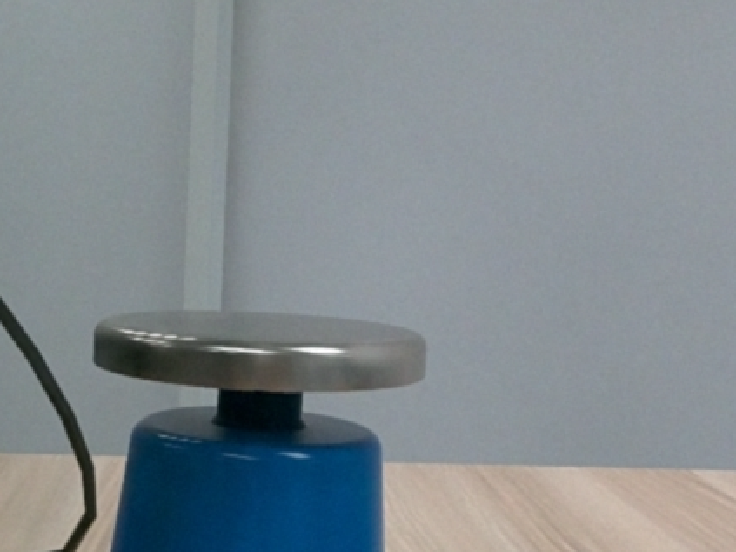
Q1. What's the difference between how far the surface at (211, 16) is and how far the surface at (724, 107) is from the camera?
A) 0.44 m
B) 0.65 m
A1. A

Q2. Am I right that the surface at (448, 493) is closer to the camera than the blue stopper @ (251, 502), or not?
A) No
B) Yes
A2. A

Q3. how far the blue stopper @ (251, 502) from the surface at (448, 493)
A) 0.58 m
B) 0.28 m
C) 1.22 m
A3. A

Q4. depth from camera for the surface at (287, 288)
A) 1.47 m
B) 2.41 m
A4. A

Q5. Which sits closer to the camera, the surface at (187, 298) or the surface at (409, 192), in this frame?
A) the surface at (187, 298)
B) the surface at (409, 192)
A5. B

